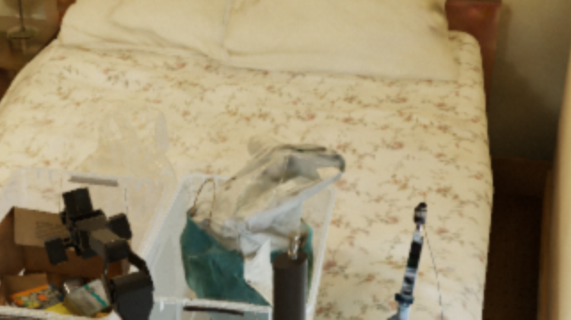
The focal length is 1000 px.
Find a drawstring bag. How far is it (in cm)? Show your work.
Pixel: (274, 201)
Opposite edges: (229, 248), (297, 142)
Apparent span = √((297 - 229)² + (248 - 142)²) = 126 px
Actual span ≈ 29.0 cm
Depth = focal length × actual span / apparent span = 1000 × 29.0 / 126 = 230.2 cm
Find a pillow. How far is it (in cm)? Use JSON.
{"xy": [166, 13], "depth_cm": 362.9}
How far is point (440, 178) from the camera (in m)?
2.940
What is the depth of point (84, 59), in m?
3.481
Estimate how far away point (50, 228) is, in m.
2.312
